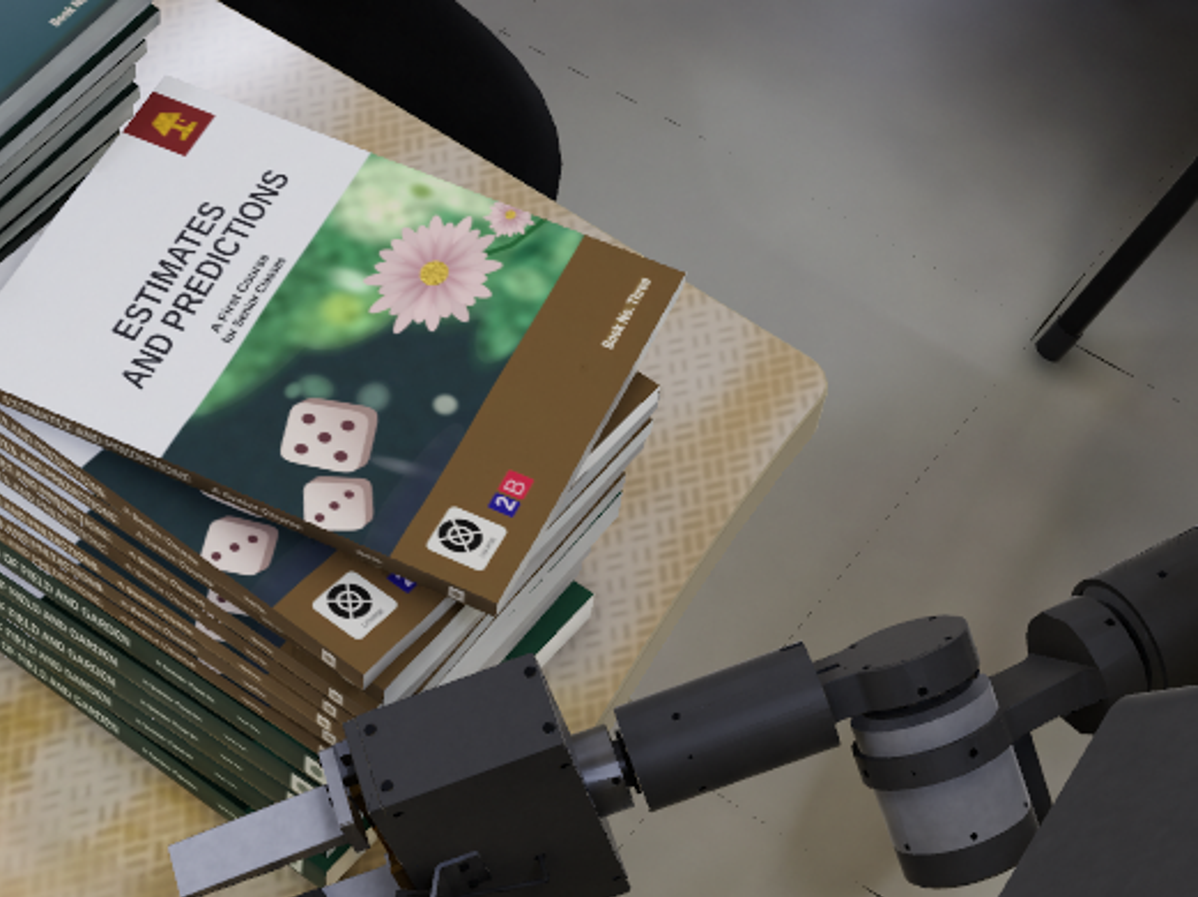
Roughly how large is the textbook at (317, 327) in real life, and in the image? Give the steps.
Real size: about 27.2 cm
Edge pixels: (57, 215), (592, 446)
Size in pixels = sqrt((592 - 57)^2 + (446 - 215)^2) = 583 px
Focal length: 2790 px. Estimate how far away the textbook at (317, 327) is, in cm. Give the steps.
Depth = focal length * real size / size in pixels = 2790 * 27.2 / 583 = 130.2 cm
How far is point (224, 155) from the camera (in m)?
1.315
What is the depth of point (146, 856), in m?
1.317
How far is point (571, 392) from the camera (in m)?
1.241
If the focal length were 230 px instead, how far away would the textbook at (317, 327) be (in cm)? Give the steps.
Depth = focal length * real size / size in pixels = 230 * 27.2 / 583 = 10.7 cm
